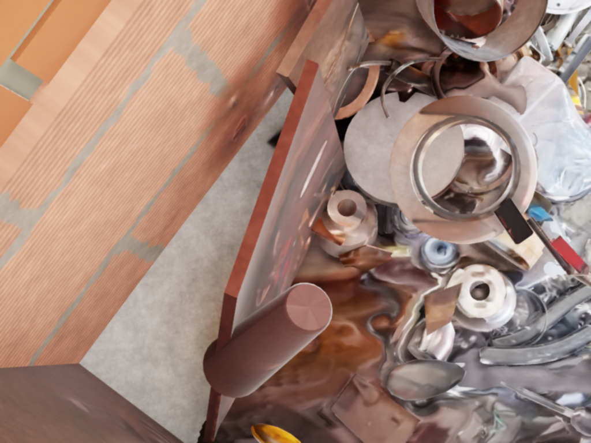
1. At what distance from the camera does the wide thin-walled ring at x=512, y=27 appear (m)?
1.036
2. Any idea how far the surface at x=92, y=6 is from the curved grey bar at x=570, y=343 (m)?
0.554
3. In terms of distance from the camera, does the surface at x=398, y=169 exceed the surface at x=378, y=106? Return a boolean.
false
4. How far into the scene is the curved grey bar at x=570, y=343, counting from the camera (m)?
1.031
5. Depth reading at the surface at x=463, y=263 (m)?
1.050
